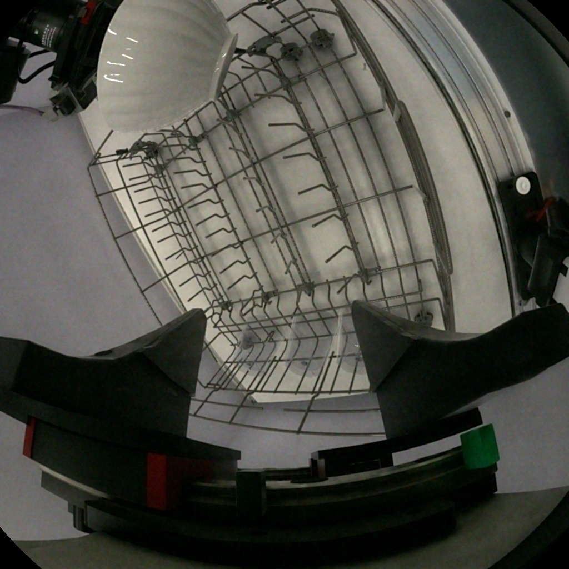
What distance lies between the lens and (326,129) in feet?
0.98

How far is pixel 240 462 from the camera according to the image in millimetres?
576

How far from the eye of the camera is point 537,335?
3.1cm

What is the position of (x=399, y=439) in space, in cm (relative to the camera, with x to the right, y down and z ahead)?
(3.5, 4.8, 6.4)

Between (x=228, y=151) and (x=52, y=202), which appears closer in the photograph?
(x=228, y=151)

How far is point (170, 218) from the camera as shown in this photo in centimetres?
52.8

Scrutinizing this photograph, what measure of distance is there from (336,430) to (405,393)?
0.55 meters

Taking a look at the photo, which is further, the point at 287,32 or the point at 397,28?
the point at 287,32

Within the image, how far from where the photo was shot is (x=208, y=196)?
46.3 cm

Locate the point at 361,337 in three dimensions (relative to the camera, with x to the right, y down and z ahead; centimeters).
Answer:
(4.2, 2.9, 13.4)

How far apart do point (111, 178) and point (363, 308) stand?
28.47 inches

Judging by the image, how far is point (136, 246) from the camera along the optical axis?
631mm

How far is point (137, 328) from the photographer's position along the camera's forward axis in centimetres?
57.1

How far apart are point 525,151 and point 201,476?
1.508ft

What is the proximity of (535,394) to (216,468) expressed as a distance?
58.3 centimetres

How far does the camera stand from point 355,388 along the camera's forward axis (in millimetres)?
552

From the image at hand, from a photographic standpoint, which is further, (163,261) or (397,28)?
(163,261)
